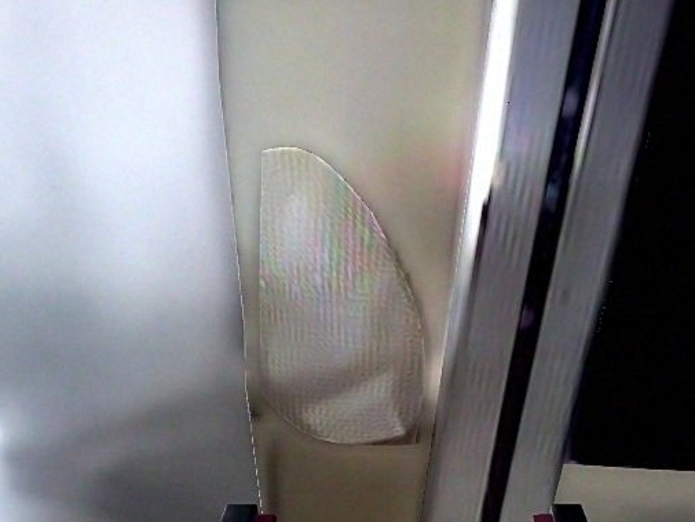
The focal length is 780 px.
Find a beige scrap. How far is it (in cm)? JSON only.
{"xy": [340, 303], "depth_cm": 40.0}
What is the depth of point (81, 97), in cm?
35.3
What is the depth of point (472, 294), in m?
0.40
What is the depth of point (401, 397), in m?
0.43
